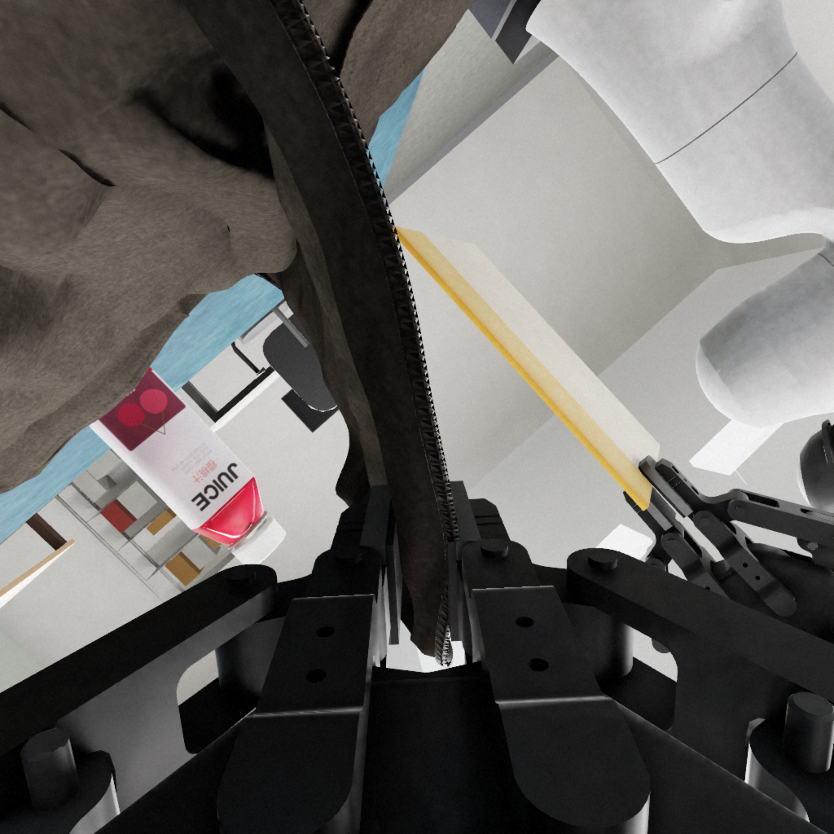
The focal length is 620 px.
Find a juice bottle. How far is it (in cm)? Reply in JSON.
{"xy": [234, 515], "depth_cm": 46.6}
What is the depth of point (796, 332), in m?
0.468
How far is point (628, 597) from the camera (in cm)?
9.7
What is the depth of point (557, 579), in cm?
11.3
